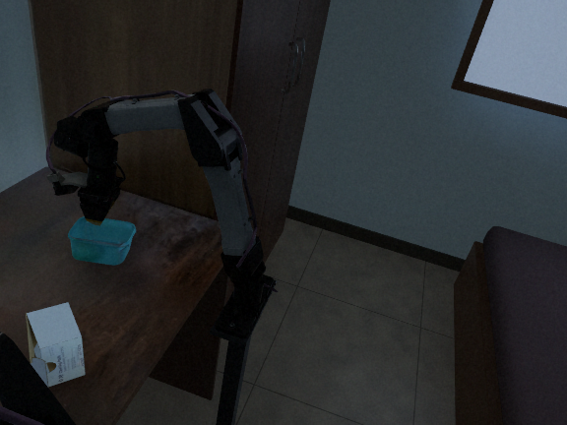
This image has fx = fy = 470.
How far is the white box located at (64,335) from me, looking through this camera?
[1] 0.792m [2] 0.421m [3] 1.490m
1
Which is nearer to the camera, would you say: the turquoise plastic container located at (110,249) or the spot at pixel (566,349)?
[1] the spot at pixel (566,349) [2] the turquoise plastic container located at (110,249)
2
I'd like the distance from the camera to the spot at pixel (120,131).
[1] 0.480m [2] 0.919m [3] 1.760m [4] 3.369m
2
